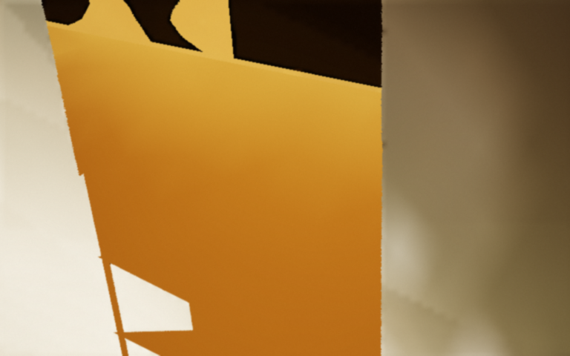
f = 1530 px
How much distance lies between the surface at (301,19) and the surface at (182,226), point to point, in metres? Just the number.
0.133
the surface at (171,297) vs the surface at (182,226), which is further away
surface at (182,226)
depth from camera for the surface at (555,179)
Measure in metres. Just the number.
0.411
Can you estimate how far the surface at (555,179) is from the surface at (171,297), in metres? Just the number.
0.155
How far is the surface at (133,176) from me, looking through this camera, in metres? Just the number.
0.819
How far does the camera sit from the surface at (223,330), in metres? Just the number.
0.747
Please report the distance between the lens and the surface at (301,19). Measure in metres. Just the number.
0.832
